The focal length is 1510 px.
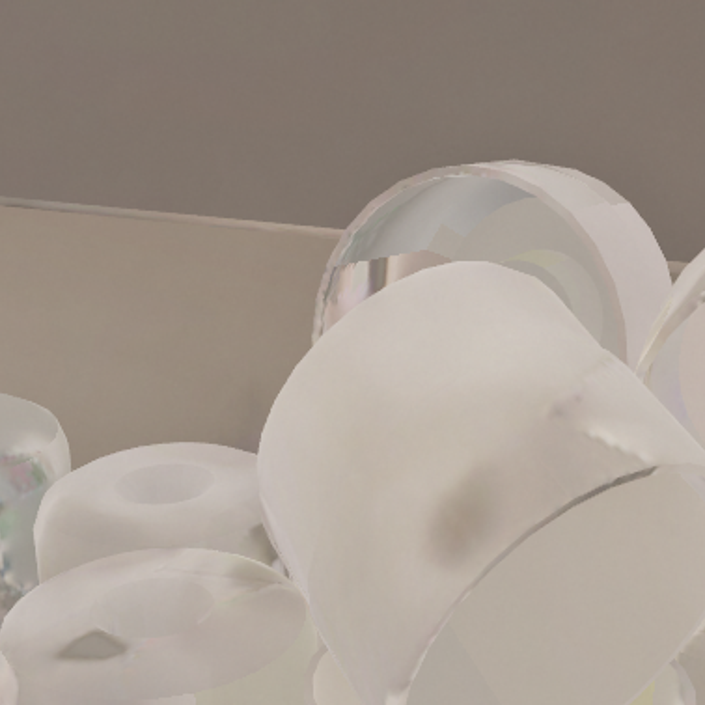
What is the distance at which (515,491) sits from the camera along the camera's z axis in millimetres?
197

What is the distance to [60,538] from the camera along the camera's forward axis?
0.301 metres

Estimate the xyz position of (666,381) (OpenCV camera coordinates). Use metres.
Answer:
(0.060, 0.006, 0.290)

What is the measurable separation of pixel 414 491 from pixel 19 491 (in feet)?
0.487

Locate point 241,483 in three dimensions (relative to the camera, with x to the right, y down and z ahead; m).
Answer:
(-0.023, 0.028, 0.316)

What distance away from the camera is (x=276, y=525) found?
0.757 feet

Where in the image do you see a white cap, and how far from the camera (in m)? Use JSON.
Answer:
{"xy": [401, 469], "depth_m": 0.207}

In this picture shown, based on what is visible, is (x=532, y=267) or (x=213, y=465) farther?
(x=213, y=465)

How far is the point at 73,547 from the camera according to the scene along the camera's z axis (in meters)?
0.298

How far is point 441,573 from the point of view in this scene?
197 millimetres

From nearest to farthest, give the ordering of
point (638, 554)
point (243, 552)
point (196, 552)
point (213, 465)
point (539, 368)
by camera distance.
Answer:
1. point (539, 368)
2. point (638, 554)
3. point (196, 552)
4. point (243, 552)
5. point (213, 465)

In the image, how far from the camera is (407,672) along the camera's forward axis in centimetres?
19.9

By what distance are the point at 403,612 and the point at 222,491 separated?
0.386 ft

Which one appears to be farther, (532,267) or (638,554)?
(532,267)

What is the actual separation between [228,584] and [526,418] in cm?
8.2

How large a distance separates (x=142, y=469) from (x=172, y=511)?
1.02 inches

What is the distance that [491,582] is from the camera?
25.7 cm

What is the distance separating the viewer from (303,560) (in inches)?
8.82
